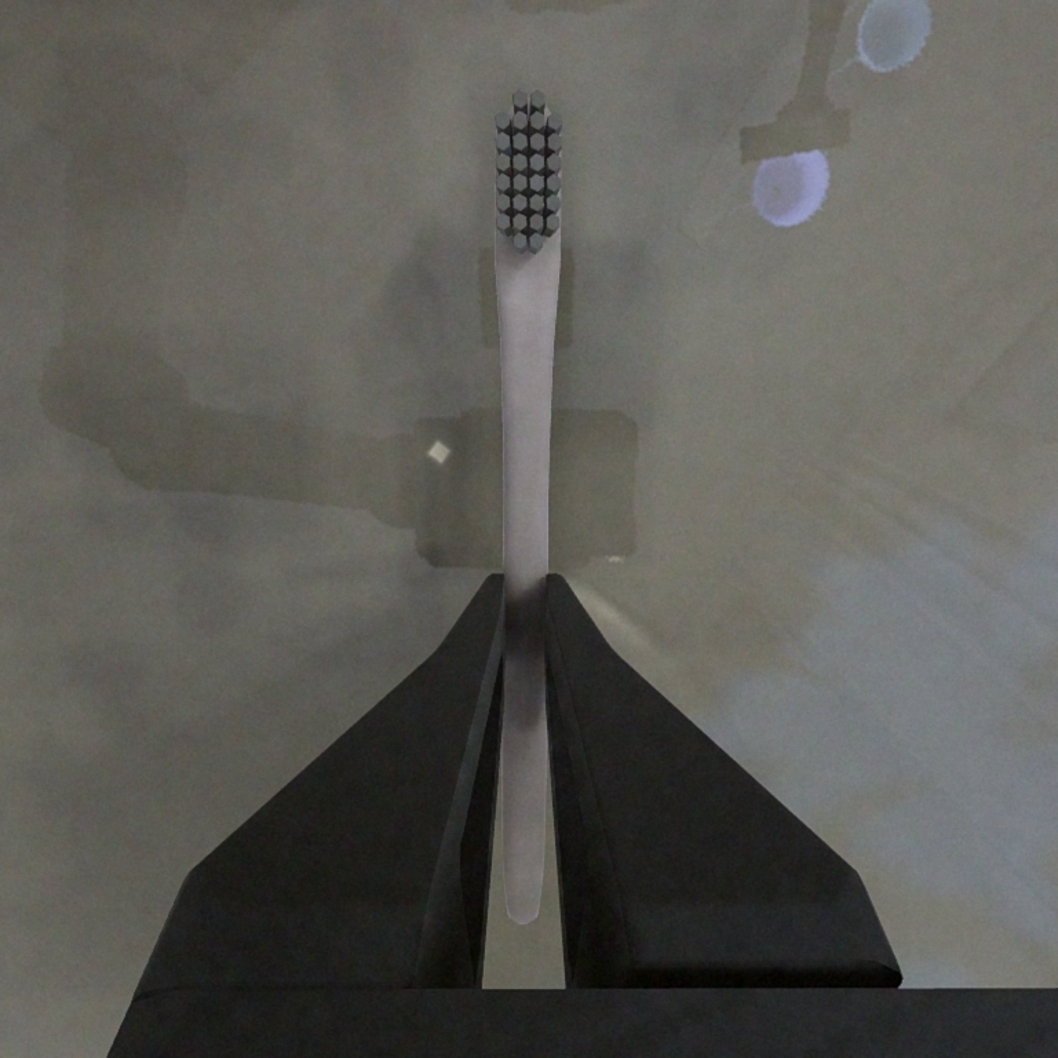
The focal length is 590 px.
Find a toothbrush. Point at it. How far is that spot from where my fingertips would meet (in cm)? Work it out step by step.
Where the fingertips would meet: pixel (525, 597), depth ≈ 11.9 cm
Toothbrush: pixel (528, 353), depth ≈ 10.0 cm
Forward = object depth - fingertip depth = 10.0 - 11.9 = -1.9 cm
Right of the fingertips ≈ 0.1 cm
Down from the fingertips ≈ -4.4 cm
Distance = sqrt(forward^2 + right^2 + down^2) = sqrt((-1.9)^2 + 0.1^2 + (-4.4)^2) = 4.8 cm
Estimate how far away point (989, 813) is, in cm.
18.3
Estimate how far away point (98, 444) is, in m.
0.14
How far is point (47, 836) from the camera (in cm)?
18.5
